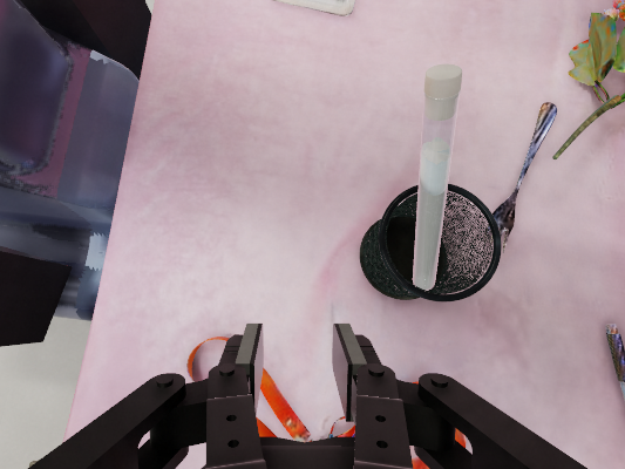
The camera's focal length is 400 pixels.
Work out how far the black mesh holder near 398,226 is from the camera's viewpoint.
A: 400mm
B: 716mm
A
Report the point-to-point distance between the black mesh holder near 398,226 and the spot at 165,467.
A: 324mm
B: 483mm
A
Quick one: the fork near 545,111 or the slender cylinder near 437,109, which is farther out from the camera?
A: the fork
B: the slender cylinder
A
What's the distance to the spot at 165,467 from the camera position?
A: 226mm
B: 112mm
B
